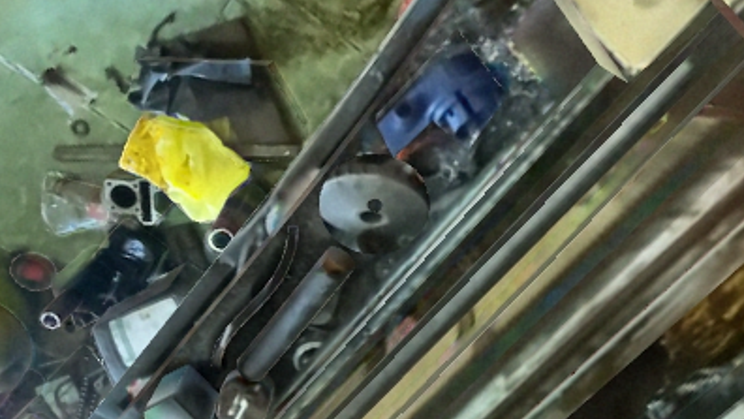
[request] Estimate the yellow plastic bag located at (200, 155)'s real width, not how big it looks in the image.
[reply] About 13.4 cm.
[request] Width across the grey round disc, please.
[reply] About 10.1 cm, judging by the image.
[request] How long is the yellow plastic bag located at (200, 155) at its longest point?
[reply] It comes to about 19.7 cm.
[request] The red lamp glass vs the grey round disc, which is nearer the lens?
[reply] The grey round disc, by the look of it.
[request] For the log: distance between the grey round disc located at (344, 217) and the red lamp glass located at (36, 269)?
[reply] Around 93.3 cm, point to point.
